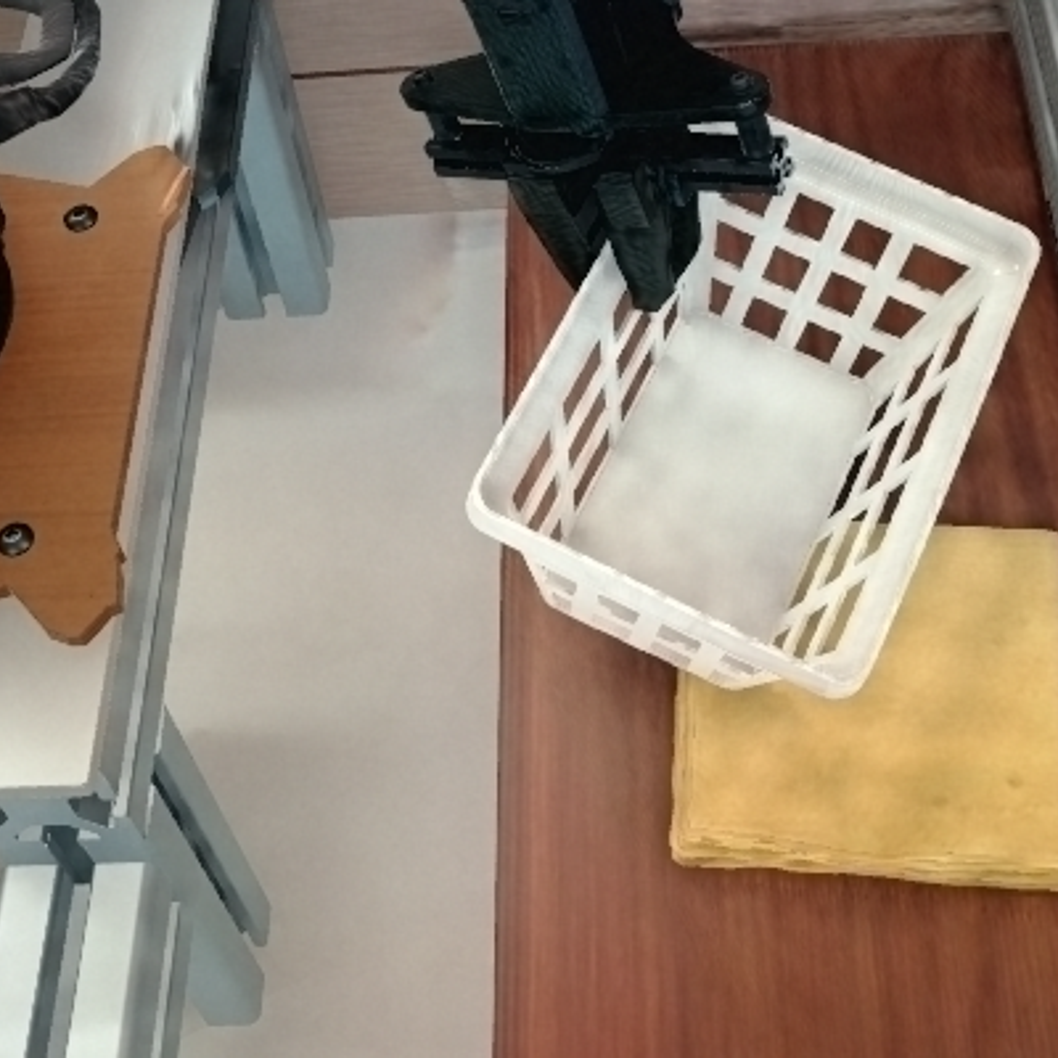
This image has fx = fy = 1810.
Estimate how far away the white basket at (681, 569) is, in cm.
48.8
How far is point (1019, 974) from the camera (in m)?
0.435
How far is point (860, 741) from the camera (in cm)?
46.5
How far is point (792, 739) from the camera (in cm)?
46.6
